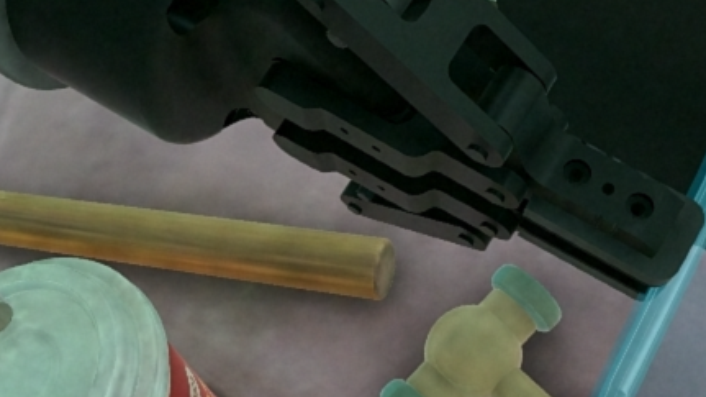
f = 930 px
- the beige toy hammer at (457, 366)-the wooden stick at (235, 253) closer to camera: the beige toy hammer
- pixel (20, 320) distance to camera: 28.2 cm
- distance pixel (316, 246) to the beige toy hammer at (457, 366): 8.3 cm
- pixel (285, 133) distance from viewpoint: 24.8 cm
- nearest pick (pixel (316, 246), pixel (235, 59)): pixel (235, 59)
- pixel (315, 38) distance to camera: 21.0 cm
